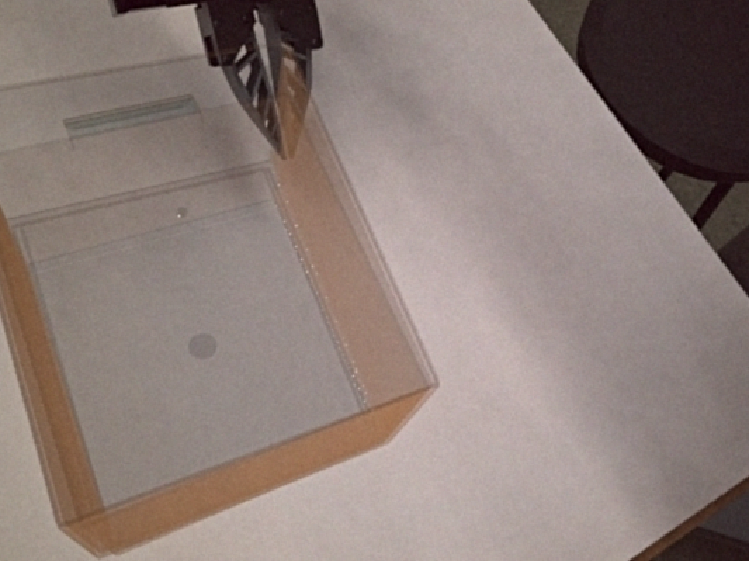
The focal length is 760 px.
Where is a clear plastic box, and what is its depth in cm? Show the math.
Location: (231, 272)
Opposite edges: (90, 70), (265, 493)
Apparent size = sqrt((265 - 90)^2 + (493 - 70)^2) = 458 px
Physical size ≈ 20.6 cm
Distance from the camera = focal length * physical size / apparent size = 760 * 20.6 / 458 = 34.2 cm
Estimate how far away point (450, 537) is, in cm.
40.9
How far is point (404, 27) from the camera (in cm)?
57.0
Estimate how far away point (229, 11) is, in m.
0.391
